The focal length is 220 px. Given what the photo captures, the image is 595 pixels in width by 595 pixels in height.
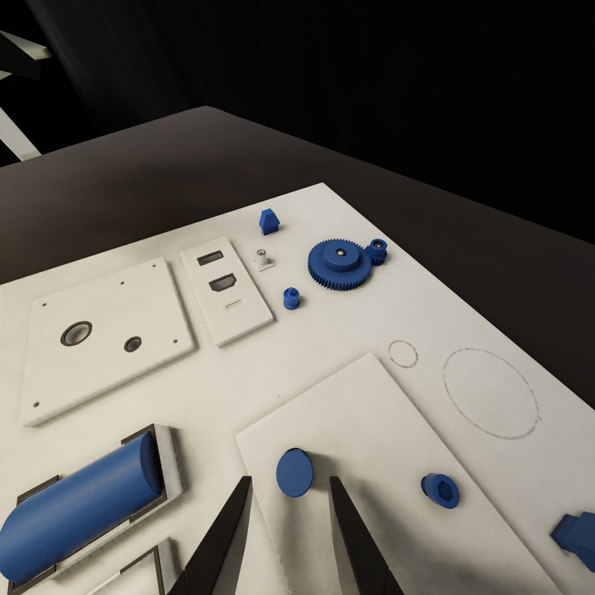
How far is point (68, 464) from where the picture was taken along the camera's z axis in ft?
0.447

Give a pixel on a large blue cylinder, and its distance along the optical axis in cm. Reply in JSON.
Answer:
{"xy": [56, 513], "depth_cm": 10.0}

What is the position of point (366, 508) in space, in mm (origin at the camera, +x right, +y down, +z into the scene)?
(35, 109, 115)

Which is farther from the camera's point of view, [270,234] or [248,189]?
[248,189]

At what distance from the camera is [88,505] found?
4.00 inches

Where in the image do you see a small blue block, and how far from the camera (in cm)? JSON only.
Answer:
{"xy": [267, 217], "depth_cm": 23.6}

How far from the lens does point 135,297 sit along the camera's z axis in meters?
0.195

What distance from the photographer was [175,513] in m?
0.124

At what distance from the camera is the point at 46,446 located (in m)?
0.141

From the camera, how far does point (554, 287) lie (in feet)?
0.722

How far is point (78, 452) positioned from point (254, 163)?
39.1 cm

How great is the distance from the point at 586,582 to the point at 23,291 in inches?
17.26

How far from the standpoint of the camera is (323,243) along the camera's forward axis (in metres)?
0.232

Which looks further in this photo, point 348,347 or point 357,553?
point 348,347

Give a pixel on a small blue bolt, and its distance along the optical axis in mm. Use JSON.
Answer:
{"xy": [442, 495], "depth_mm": 110}

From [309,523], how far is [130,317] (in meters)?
0.189

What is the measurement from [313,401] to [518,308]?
8.36 inches

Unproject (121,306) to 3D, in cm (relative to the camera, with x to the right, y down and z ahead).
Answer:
(-15.1, 0.8, 19.0)

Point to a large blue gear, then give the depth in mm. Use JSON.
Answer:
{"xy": [332, 266], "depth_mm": 207}

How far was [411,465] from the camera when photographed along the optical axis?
0.125 meters

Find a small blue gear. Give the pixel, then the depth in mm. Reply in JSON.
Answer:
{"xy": [376, 253], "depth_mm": 216}

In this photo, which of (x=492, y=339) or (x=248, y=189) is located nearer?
(x=492, y=339)

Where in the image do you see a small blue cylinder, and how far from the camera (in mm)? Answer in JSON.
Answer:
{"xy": [295, 464], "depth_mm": 97}
